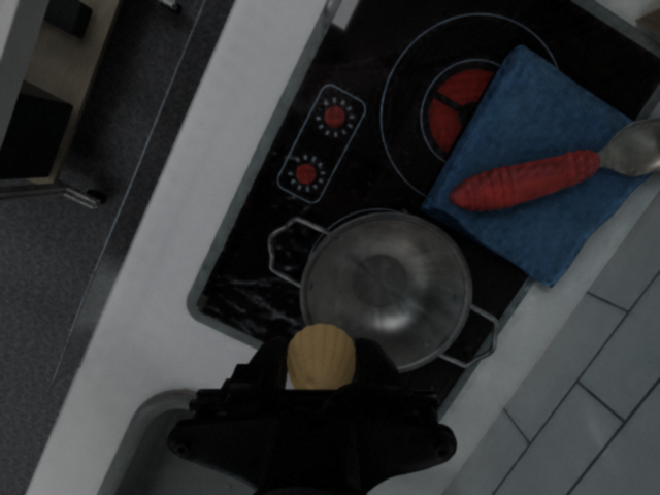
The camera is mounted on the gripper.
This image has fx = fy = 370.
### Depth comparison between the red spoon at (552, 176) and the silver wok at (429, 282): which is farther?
silver wok

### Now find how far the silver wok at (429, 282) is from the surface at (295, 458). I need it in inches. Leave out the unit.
5.9

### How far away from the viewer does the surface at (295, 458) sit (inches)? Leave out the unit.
4.3

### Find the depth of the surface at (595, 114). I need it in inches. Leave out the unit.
8.3

